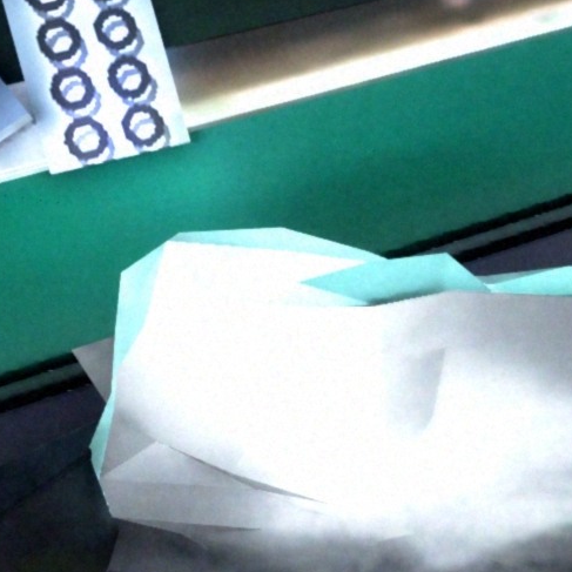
the white crumpled tissue at <280, 372> range from camera ... 8.7 centimeters
greater camera distance (the surface at <499, 78>, the surface at <189, 263>) ... the surface at <499, 78>
the surface at <321, 157> z distance from camera ... 26.6 centimeters
the surface at <334, 369> depth value ... 8.9 centimeters
dist the surface at <469, 419> to the white crumpled tissue at <280, 372> ... 2.3 centimeters
closer to viewer the surface at <469, 419> vs the surface at <438, 167> ... the surface at <469, 419>
the surface at <482, 338> depth value ... 8.3 centimeters
